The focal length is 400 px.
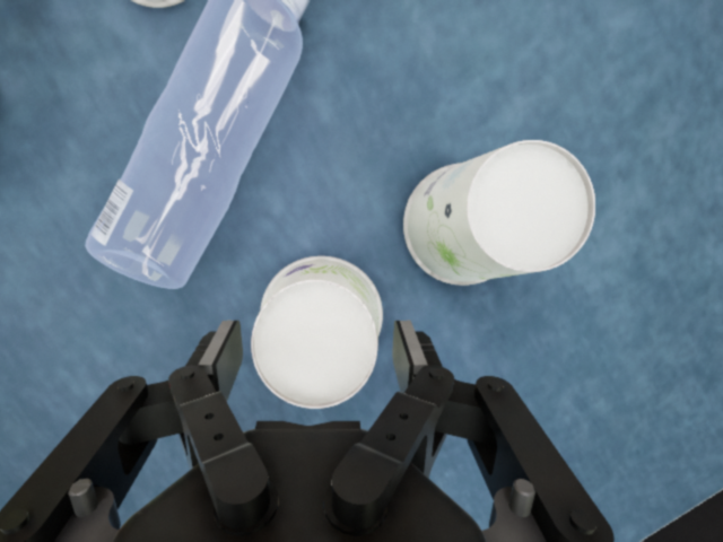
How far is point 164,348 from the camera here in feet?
0.80

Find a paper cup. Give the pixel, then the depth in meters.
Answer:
[325,313], 0.169 meters

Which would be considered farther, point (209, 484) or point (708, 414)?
point (708, 414)

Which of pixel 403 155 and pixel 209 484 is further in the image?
pixel 403 155

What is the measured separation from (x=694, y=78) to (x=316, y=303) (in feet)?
0.90

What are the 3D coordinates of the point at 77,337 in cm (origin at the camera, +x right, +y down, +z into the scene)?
(-17.7, 4.1, 23.9)

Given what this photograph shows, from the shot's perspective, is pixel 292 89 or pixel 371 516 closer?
pixel 371 516

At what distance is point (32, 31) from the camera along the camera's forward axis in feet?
0.76

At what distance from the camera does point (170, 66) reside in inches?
9.38

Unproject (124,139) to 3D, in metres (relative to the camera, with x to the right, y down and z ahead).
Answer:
(-0.145, -0.081, 0.238)

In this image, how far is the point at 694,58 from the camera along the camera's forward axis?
0.26 metres

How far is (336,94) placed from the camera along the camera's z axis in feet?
0.81

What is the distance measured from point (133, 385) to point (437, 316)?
0.577 feet

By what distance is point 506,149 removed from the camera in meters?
0.17

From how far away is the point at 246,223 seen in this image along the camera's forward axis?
0.24 m

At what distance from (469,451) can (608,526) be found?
0.18 meters

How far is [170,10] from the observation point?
0.24 meters

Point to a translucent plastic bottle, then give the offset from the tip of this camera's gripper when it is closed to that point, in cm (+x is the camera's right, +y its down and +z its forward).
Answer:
(150, 245), offset (-8.3, -4.3, 0.6)

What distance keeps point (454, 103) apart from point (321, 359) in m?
0.18
